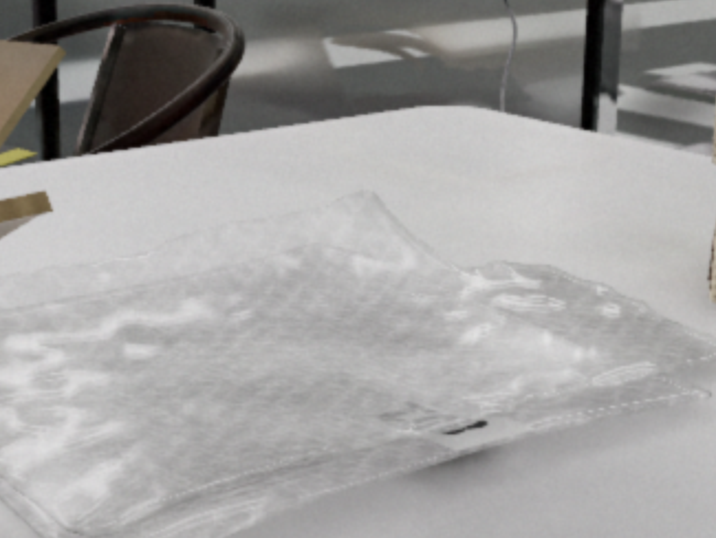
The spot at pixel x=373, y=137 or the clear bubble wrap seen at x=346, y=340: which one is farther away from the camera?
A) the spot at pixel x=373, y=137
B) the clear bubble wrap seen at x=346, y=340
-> A
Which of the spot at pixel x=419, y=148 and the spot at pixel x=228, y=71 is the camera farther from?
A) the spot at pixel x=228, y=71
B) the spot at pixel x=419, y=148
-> A
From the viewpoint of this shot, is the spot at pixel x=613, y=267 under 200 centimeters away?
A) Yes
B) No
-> A
